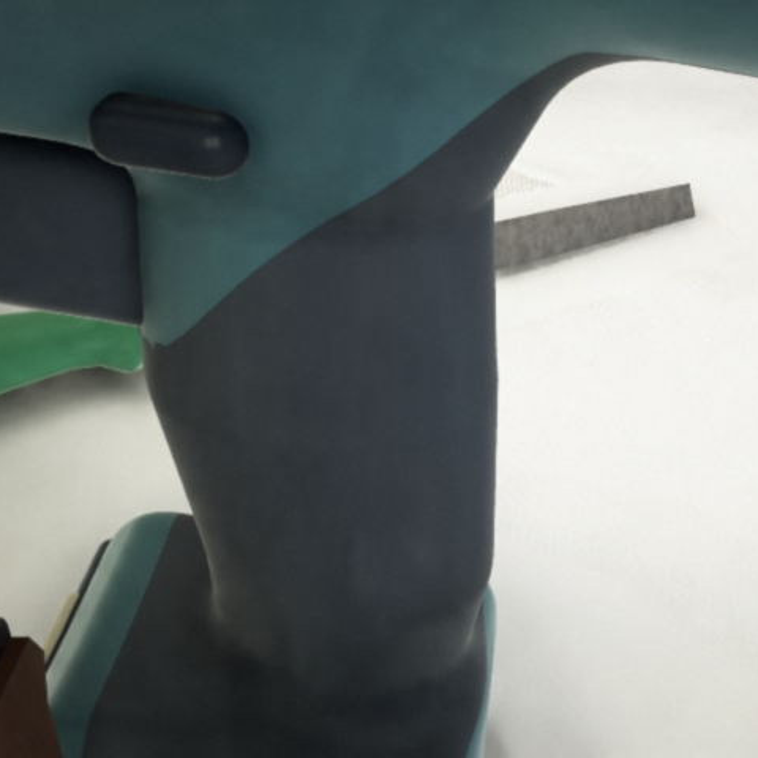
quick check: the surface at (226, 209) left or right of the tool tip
Left
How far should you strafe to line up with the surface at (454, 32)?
Right 0.4 centimetres
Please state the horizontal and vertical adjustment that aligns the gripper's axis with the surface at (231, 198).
Left 1.9 centimetres, up 5.6 centimetres
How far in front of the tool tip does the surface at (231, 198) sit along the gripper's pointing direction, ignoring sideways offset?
Approximately 1.6 centimetres
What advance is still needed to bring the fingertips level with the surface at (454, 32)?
Approximately 0.8 centimetres
